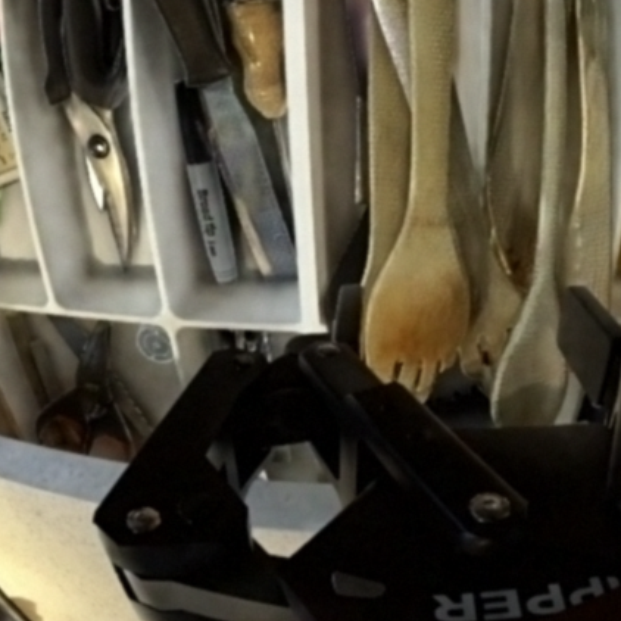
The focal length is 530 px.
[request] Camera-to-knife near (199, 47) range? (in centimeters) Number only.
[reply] 25.2
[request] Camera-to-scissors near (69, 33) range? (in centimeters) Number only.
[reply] 26.2
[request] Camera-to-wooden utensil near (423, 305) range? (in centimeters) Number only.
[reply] 28.3
